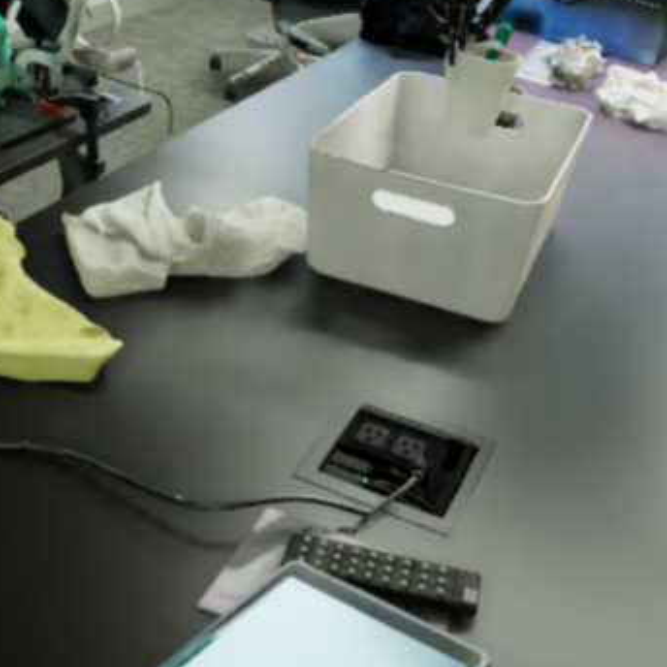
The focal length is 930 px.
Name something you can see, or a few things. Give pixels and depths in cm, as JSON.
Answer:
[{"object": "crumpled white ball", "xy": [578, 72], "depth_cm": 196.3}, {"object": "white towel", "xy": [113, 262], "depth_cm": 113.3}, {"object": "white bin", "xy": [421, 214], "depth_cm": 138.3}, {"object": "white cup", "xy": [470, 72], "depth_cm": 122.6}]

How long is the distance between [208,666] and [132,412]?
0.361 m

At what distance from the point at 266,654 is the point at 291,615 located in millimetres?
43

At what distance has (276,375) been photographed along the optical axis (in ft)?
3.346

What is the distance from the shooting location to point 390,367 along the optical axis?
3.464 ft

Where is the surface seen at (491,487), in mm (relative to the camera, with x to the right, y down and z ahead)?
(153, 150, 900)

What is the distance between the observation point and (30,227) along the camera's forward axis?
48.88 inches

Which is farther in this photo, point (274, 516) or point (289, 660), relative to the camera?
point (274, 516)

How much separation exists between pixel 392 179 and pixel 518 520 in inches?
17.23

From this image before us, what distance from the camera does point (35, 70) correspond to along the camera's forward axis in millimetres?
1408

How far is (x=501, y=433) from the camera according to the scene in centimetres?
97.4

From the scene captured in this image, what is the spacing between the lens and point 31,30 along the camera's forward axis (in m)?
1.369

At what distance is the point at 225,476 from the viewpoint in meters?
0.873

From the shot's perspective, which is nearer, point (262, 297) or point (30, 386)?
point (30, 386)

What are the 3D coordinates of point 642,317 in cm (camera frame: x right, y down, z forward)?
(39.9, -2.0, 121.4)

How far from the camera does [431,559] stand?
81.0 centimetres

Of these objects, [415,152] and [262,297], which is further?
[415,152]

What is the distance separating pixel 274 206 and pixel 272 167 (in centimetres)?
20.9
